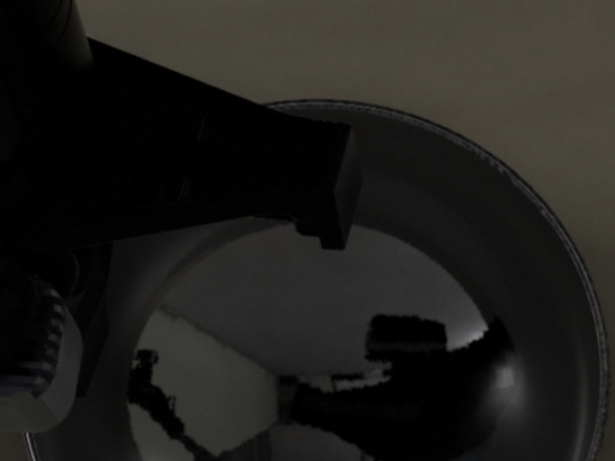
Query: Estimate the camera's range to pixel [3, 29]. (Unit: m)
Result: 0.517 m
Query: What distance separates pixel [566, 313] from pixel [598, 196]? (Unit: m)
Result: 0.072 m
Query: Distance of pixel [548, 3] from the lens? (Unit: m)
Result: 0.717 m
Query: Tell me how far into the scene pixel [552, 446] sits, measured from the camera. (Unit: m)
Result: 0.634 m
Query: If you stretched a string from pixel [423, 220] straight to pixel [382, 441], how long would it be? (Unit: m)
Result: 0.057 m
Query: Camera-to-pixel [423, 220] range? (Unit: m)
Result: 0.659 m
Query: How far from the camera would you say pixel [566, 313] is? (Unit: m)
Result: 0.631 m
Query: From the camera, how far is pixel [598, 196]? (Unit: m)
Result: 0.695 m
